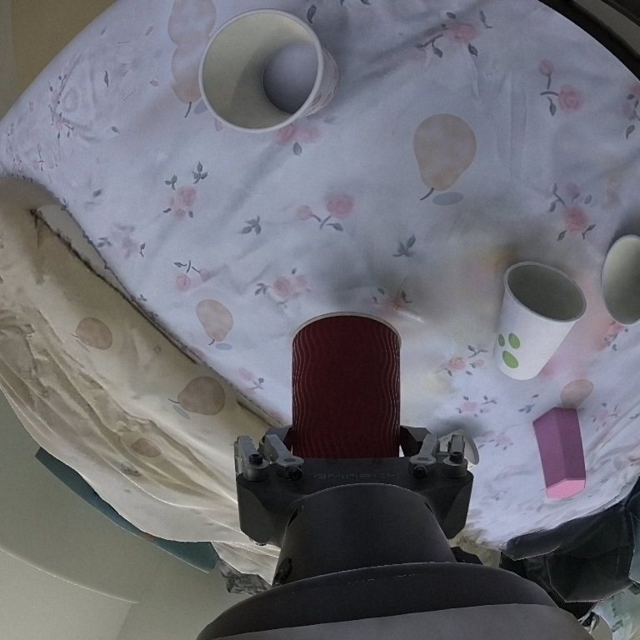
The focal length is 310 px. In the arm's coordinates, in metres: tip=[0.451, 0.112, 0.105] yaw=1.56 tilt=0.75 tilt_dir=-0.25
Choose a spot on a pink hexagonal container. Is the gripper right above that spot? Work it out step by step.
Pink hexagonal container: at (556, 472)
Going straight down, the gripper lands at: (368, 327)
Gap right in the image ≈ 0.240 m
Gap up in the image ≈ -0.090 m
Image right, in the arm's axes = (cos(yaw), sin(yaw)) = (cos(1.56), sin(1.56)) = (0.011, 1.000)
Image up, in the arm's axes = (-sin(yaw), cos(yaw)) = (-1.000, 0.011)
Move = gap right × image right + gap up × image up = 0.240 × (0.011, 1.000) + (-0.090) × (-1.000, 0.011) = (0.093, 0.239) m
New position = tip + move = (0.451, 0.112) + (0.093, 0.239) = (0.544, 0.351) m
Length of the move = √(0.093² + 0.239²) = 0.256 m
Lined up (within 0.02 m)? 0.256 ≥ 0.02, so no
